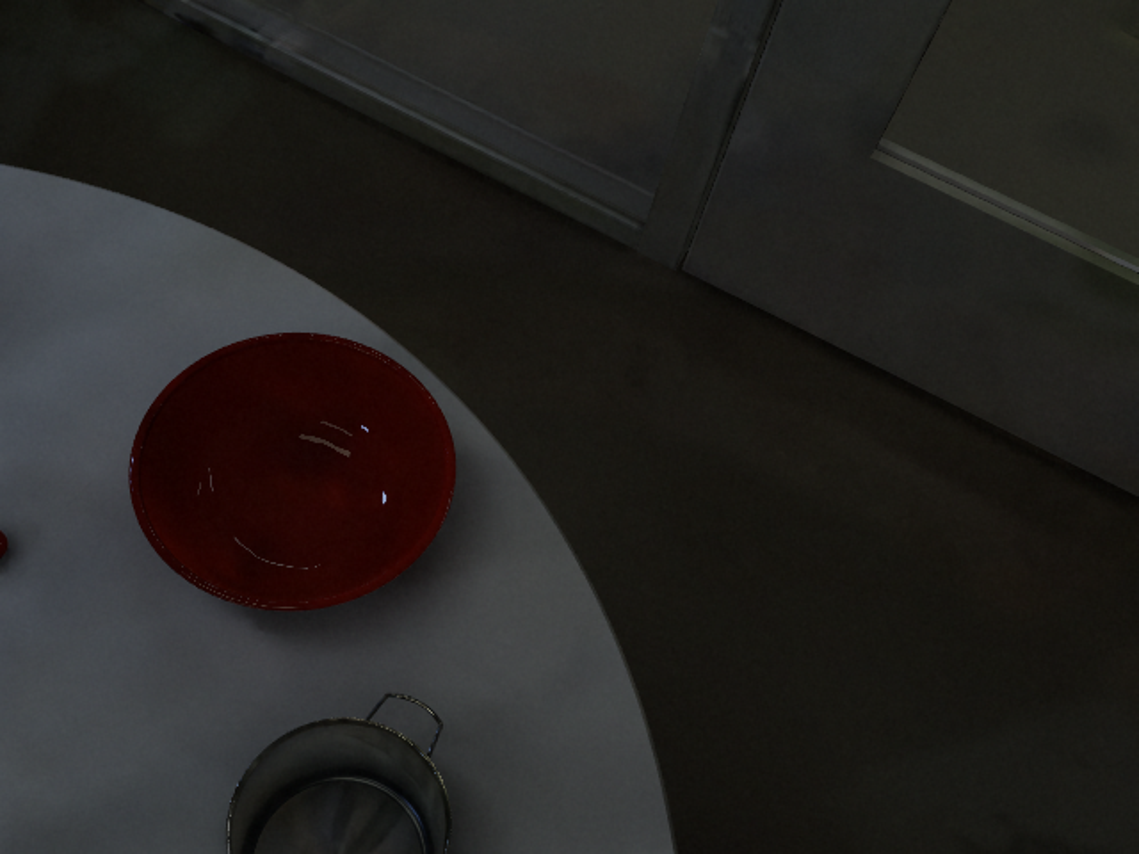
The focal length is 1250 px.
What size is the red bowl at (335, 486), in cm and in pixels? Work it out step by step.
Real span ~ 16.1 cm
Opposite edges: (128, 472), (455, 472)
Apparent span = 455 - 128 = 327 px
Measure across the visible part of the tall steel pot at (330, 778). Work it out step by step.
Real span ~ 8.4 cm
Opposite edges: (244, 773), (439, 773)
Apparent span = 439 - 244 = 195 px
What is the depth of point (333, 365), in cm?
68.7
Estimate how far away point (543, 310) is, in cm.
173.7
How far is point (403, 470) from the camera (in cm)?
68.4
